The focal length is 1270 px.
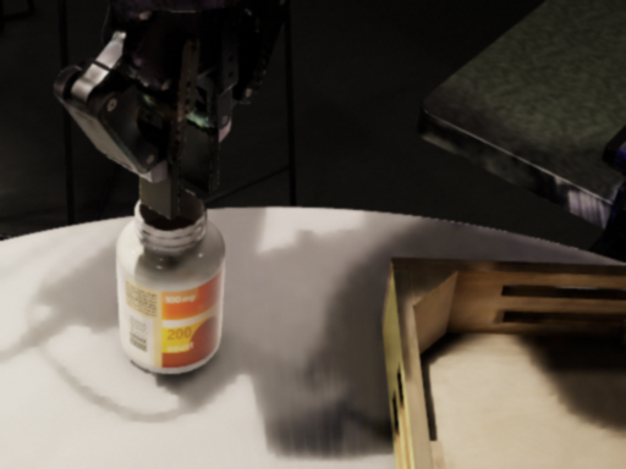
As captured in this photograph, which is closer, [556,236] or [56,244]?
[56,244]

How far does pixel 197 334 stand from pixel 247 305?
0.067 meters

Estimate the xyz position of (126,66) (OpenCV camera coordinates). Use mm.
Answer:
(-80, -72, 544)

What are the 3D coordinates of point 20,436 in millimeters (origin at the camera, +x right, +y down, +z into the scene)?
(-149, 103, 646)

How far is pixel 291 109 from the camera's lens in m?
2.064

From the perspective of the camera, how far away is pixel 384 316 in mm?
710

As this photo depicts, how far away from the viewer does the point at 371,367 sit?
70.0 cm

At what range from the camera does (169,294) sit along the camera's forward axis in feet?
2.101

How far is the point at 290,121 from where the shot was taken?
2079mm

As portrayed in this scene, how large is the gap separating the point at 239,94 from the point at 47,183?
1911mm

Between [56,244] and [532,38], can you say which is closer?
[56,244]

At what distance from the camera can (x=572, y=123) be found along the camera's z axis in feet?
3.390

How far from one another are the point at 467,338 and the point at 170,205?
201mm

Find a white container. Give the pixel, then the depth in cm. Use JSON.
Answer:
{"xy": [176, 258], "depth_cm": 63.9}

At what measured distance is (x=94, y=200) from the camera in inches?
96.13

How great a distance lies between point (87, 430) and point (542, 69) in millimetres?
592

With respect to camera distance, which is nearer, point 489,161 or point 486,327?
point 486,327

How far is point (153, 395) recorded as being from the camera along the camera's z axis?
673mm
